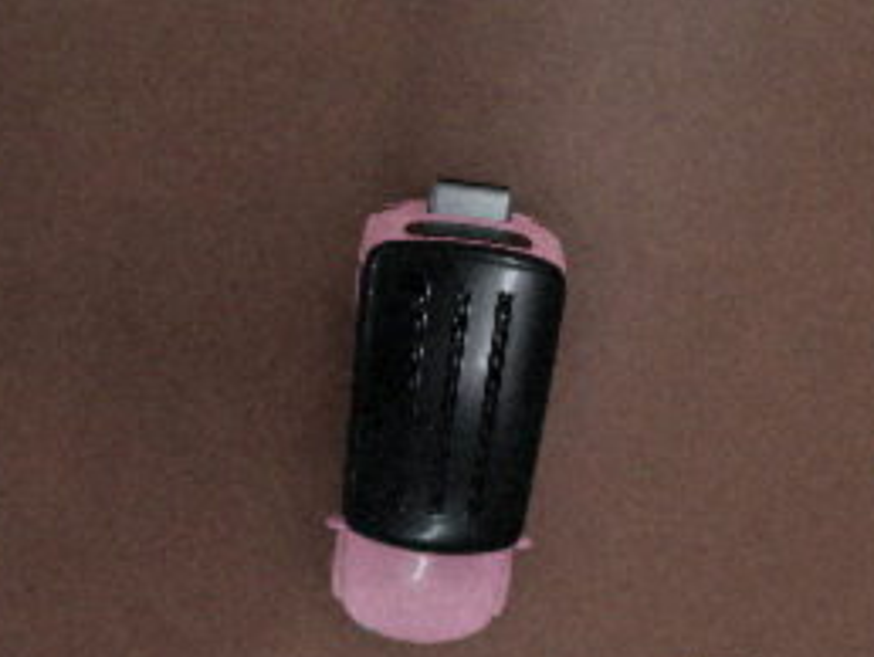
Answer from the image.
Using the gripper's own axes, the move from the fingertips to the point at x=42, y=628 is 121 millimetres left, 82 millimetres down and 97 millimetres forward.
